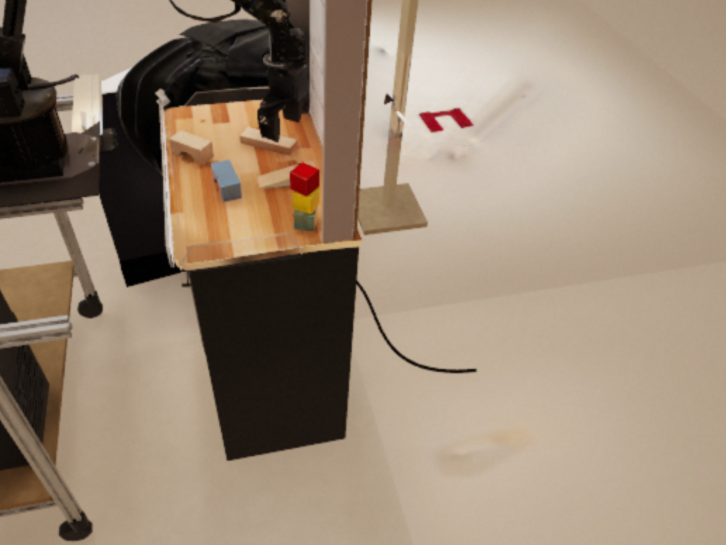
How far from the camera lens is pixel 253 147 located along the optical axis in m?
1.01

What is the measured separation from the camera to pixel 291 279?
88.9 cm

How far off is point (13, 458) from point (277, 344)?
451 mm

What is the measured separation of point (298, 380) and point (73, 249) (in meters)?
0.58

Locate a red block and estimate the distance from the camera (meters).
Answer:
[304,175], 0.819 meters

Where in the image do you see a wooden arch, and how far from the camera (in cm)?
(196, 151), 95.1 cm

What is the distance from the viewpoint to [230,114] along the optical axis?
1074mm

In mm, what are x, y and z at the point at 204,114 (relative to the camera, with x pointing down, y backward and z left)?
(-272, -1070, 275)

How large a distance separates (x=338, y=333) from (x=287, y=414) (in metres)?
0.23

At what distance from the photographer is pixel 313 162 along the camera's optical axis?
37.47 inches

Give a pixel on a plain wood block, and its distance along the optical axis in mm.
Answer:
[282,147], 990 mm

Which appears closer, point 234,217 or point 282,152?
point 234,217

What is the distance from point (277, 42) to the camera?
803 mm

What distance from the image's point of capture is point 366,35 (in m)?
0.66

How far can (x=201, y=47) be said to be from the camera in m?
1.25

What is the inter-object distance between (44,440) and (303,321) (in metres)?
0.49

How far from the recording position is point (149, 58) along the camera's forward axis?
1200 millimetres

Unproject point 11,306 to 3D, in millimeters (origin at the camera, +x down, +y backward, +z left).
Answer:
(67, -1216, 700)

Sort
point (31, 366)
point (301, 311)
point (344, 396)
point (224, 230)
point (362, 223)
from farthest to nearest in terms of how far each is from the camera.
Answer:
1. point (362, 223)
2. point (344, 396)
3. point (31, 366)
4. point (301, 311)
5. point (224, 230)

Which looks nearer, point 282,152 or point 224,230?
point 224,230

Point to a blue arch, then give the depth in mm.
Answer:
(231,189), 896 mm
